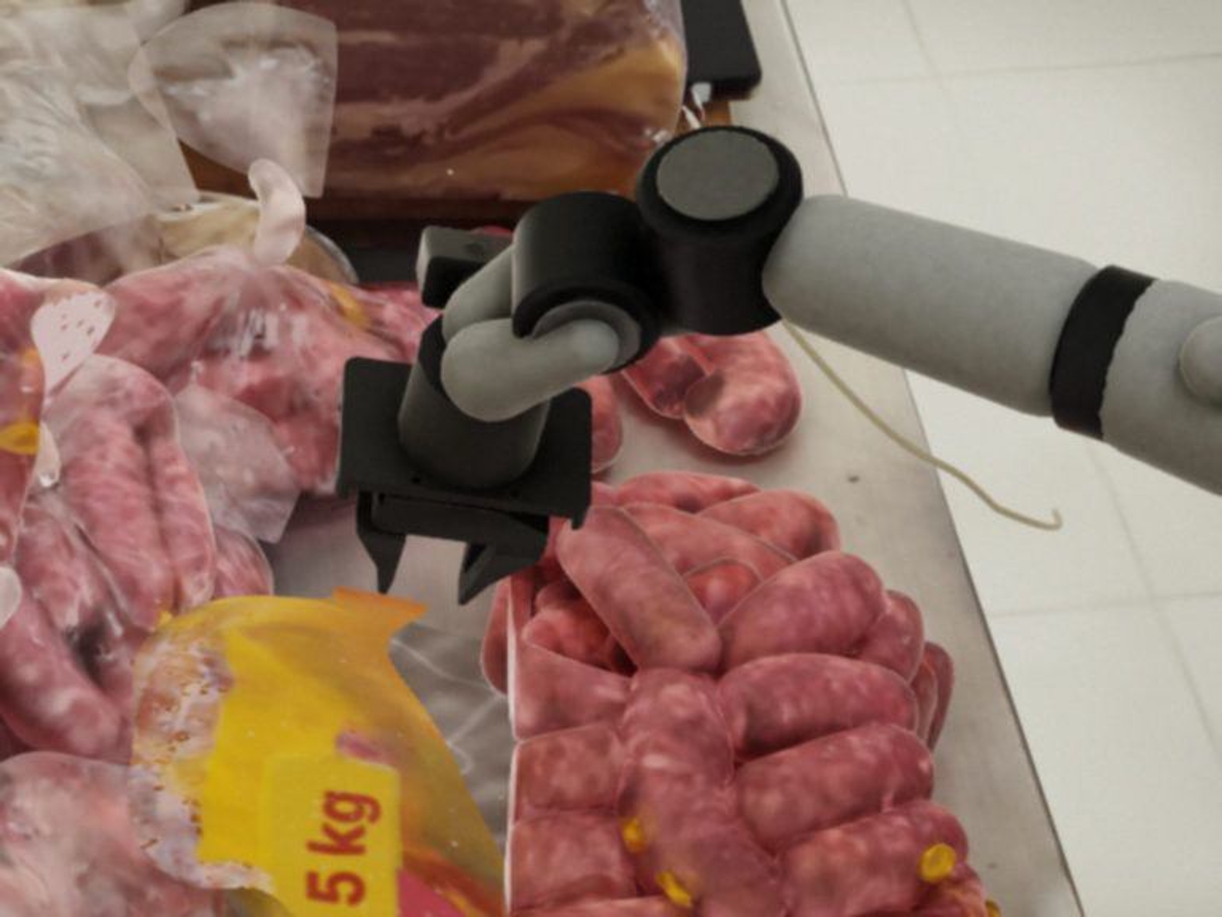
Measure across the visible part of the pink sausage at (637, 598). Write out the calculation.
Real size ≈ 3.9 cm
Opposite edges: (605, 623), (676, 570)
Size in pixels = √((676 − 605)² + (623 − 570)²) = 89 px
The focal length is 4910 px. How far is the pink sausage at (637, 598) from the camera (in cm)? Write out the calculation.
Distance from the camera = focal length × real size / size in pixels = 4910 × 3.9 / 89 = 215.2 cm
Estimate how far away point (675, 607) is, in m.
2.081
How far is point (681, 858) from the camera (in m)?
2.008
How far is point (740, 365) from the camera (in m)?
2.335
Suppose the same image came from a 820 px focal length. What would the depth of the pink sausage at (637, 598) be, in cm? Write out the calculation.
Distance from the camera = focal length × real size / size in pixels = 820 × 3.9 / 89 = 35.9 cm
